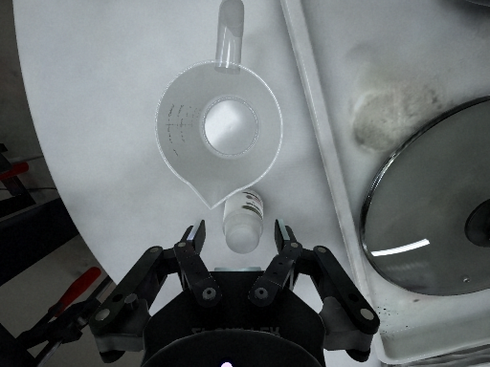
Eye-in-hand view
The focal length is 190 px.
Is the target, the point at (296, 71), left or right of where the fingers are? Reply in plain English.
To bring the tool in line with the point at (296, 71), nudge it right.

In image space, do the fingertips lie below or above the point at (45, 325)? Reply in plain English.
In the shot, the fingertips are above the point at (45, 325).

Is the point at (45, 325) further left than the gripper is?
Yes.

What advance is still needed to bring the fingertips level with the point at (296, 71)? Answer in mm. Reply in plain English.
The forward distance from the fingertips along the gripper's axis to the point at (296, 71) is 36 mm.

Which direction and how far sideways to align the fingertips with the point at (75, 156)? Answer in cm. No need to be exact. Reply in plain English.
In the left-right direction, the point at (75, 156) is displaced from the claw by 19 cm to the left.

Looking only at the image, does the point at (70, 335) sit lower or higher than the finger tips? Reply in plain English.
The point at (70, 335) is lower in the image.

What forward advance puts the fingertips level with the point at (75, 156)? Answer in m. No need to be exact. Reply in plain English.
The forward offset of the point at (75, 156) from the gripper's fingertips along the gripper's axis is 0.04 m.

